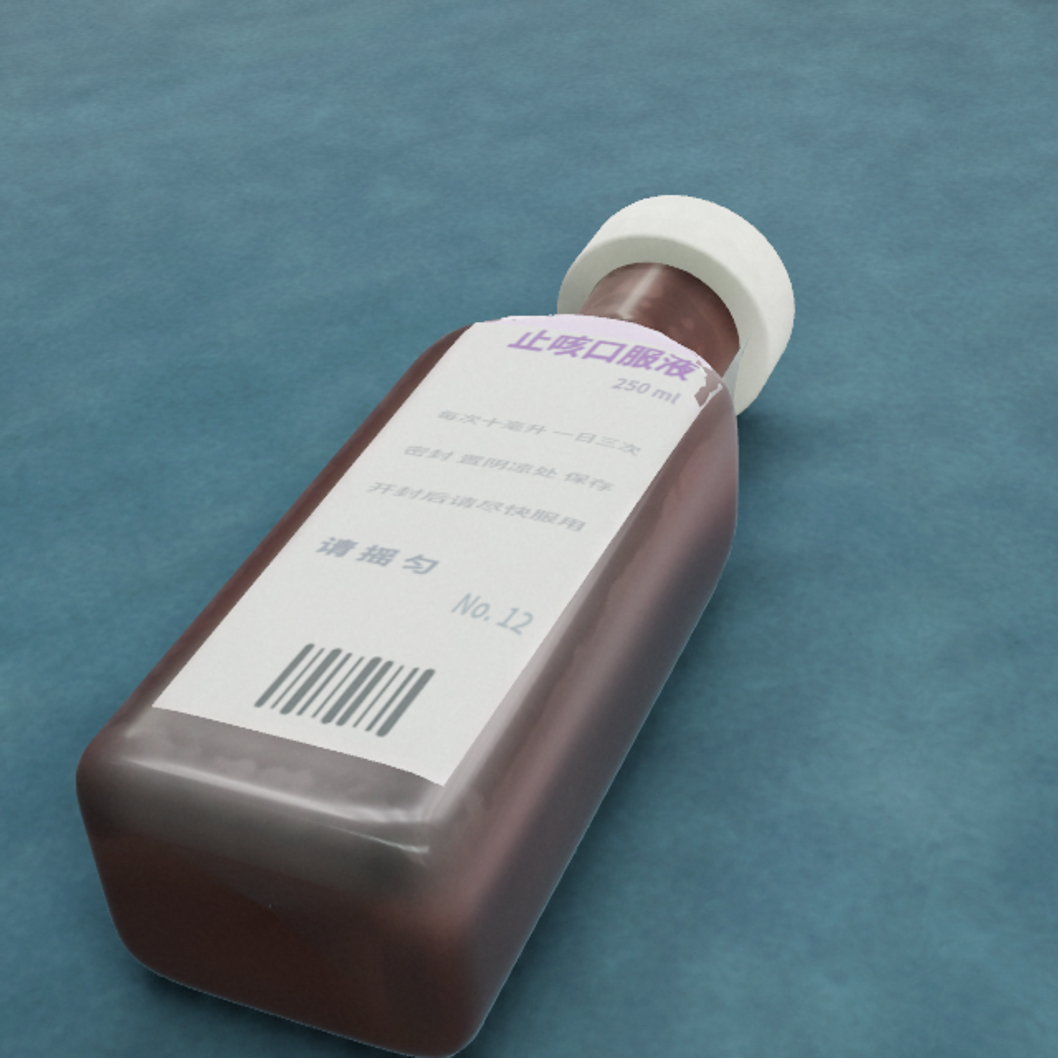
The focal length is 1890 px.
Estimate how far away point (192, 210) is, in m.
0.442
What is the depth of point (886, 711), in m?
0.290
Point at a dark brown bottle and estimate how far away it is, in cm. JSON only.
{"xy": [519, 531], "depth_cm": 25.9}
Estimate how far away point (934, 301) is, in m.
0.386
